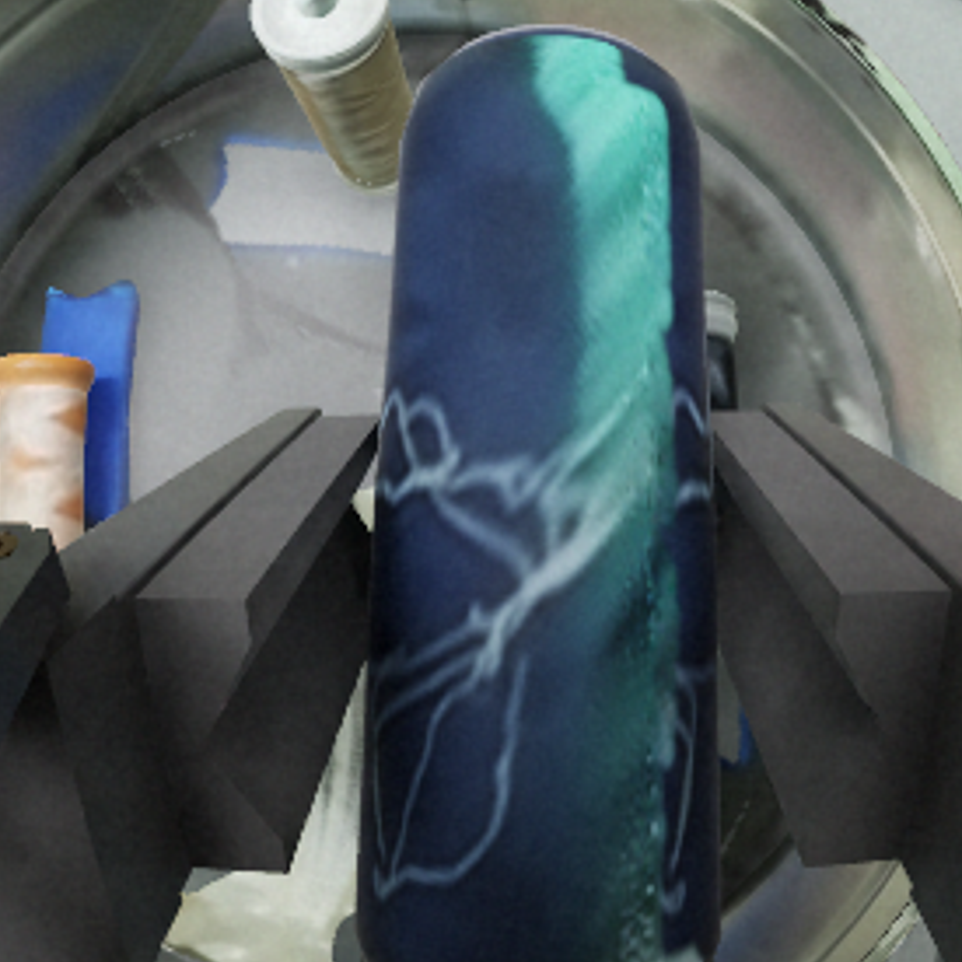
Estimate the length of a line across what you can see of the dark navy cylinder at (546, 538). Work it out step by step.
Physical size ≈ 3.4 cm
Endpoints: (371, 538), (716, 538)
Size in pixels = 716 - 371 = 345 px
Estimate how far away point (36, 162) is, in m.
0.159
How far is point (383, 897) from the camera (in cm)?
8.8
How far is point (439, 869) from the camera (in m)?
0.084
